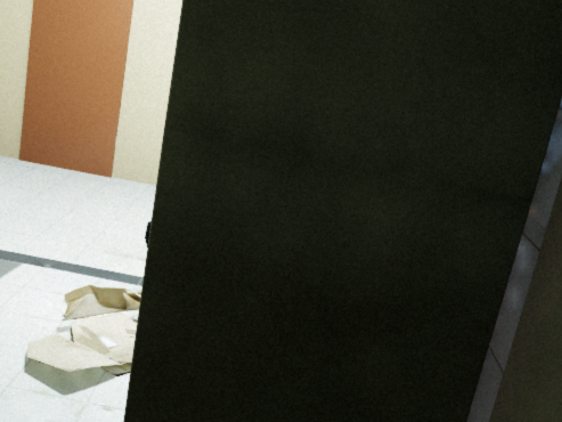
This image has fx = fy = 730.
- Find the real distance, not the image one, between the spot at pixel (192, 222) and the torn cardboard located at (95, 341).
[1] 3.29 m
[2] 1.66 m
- 2
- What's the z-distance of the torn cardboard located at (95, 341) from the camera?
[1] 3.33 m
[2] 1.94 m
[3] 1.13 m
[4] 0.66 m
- 1
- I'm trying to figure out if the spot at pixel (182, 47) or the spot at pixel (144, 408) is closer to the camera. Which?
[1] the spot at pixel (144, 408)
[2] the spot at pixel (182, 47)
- 2
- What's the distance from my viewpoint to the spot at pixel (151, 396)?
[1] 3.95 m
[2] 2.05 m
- 2
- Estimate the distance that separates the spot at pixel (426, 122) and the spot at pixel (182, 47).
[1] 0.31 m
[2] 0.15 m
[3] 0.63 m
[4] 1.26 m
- 3
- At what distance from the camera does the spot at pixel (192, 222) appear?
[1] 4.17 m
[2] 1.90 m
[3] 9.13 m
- 2
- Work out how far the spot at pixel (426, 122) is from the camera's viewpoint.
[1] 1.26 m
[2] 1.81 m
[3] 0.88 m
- 2
